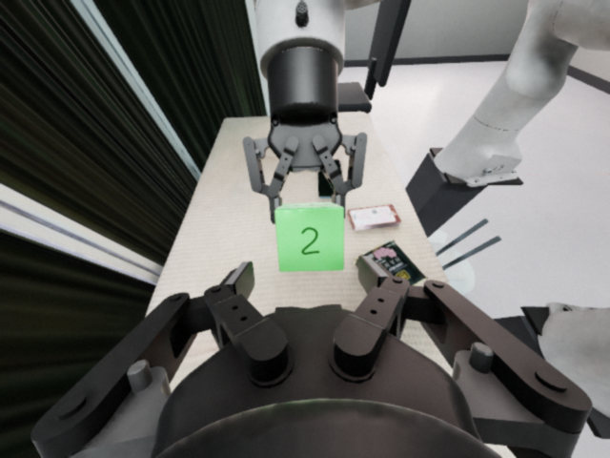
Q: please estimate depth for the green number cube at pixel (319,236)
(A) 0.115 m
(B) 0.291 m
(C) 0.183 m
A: (C)
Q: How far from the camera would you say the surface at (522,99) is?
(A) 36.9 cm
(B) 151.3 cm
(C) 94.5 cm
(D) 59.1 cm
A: (A)
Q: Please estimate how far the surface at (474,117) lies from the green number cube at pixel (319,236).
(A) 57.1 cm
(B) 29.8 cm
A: (A)
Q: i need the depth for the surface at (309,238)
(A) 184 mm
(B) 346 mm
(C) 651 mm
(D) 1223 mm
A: (A)
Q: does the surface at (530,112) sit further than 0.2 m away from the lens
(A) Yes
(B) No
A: (A)
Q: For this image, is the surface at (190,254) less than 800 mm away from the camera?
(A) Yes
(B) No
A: (A)
